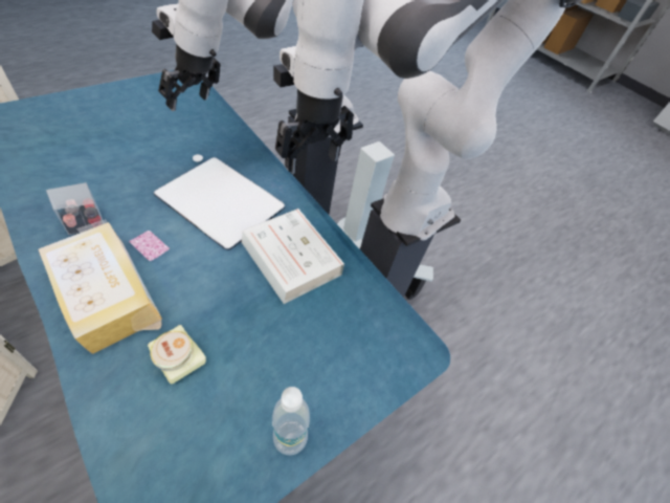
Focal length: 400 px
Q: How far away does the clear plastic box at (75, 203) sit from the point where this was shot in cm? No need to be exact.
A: 90 cm.
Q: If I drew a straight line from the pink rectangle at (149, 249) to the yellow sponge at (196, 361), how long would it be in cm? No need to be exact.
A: 33 cm.
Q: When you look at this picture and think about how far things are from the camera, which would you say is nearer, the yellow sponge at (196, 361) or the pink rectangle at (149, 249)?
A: The yellow sponge.
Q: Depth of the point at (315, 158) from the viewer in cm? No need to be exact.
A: 140 cm.
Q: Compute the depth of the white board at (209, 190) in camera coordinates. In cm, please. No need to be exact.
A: 110 cm.
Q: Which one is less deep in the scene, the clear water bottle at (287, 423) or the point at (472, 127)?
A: The clear water bottle at (287, 423).
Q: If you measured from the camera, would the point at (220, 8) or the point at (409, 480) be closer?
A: The point at (220, 8).
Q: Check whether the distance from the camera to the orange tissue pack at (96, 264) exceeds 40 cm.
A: Yes.
